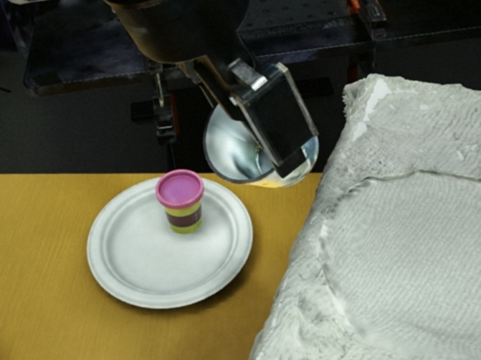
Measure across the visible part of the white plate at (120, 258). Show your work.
Real size ~ 17.2 cm
Opposite edges: (87, 242), (252, 242)
Size in pixels = 252 - 87 = 165 px
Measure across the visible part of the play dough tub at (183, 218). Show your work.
Real size ~ 3.7 cm
Opposite edges: (167, 221), (202, 214)
Size in pixels = sqrt((202 - 167)**2 + (221 - 214)**2) = 36 px
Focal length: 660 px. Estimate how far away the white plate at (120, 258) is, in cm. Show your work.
Distance from the camera = focal length * real size / size in pixels = 660 * 17.2 / 165 = 68.8 cm
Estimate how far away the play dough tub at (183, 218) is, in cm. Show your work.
Distance from the camera = focal length * real size / size in pixels = 660 * 3.7 / 36 = 67.8 cm
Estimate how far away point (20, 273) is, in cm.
69.2
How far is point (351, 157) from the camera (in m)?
0.548
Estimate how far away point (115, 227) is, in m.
0.716
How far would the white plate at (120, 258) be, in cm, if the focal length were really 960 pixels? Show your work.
Distance from the camera = focal length * real size / size in pixels = 960 * 17.2 / 165 = 100.1 cm
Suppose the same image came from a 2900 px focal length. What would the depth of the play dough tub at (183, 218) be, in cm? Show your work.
Distance from the camera = focal length * real size / size in pixels = 2900 * 3.7 / 36 = 298.1 cm
